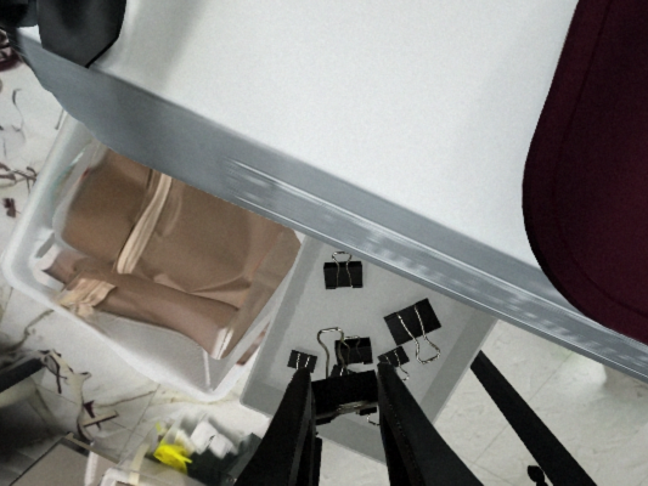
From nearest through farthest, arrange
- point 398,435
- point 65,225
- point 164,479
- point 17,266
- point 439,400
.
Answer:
point 398,435
point 439,400
point 65,225
point 17,266
point 164,479

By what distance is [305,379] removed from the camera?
8.4 centimetres

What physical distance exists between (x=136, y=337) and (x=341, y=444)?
0.800 feet

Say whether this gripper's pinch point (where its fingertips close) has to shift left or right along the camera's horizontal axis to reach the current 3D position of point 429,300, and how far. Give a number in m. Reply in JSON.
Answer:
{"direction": "right", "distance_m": 0.066}

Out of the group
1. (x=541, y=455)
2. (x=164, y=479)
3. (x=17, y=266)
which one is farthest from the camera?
(x=164, y=479)

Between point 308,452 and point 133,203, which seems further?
point 133,203

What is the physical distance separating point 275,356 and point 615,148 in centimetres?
20.9

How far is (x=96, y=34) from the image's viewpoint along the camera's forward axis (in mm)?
104

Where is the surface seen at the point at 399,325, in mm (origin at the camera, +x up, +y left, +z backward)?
(-55, -51, -181)

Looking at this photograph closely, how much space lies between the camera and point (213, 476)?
975 mm

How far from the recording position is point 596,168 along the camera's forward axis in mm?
81

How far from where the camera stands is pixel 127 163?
0.824 ft

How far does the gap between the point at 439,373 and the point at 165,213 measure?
0.27 meters

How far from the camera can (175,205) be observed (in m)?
0.27

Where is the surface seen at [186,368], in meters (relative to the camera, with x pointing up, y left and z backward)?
(-0.139, 0.150, -0.309)

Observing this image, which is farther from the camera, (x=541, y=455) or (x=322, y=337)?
(x=541, y=455)

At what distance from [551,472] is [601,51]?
69.9cm

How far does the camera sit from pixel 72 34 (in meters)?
0.10

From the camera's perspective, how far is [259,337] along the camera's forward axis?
11.02 inches

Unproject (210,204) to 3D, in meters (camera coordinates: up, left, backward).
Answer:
(0.038, 0.111, -0.276)

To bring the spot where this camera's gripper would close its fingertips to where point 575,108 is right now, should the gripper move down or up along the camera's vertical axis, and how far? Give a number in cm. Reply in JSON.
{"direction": "up", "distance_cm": 8.8}

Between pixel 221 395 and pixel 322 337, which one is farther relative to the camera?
pixel 221 395

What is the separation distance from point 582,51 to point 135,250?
32.2 cm

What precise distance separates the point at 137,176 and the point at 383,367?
0.886 ft

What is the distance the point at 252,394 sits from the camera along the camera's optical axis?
194 mm

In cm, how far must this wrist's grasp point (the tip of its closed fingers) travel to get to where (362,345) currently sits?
9.7

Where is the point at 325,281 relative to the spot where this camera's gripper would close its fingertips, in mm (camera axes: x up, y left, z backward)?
(21, 6, -87)
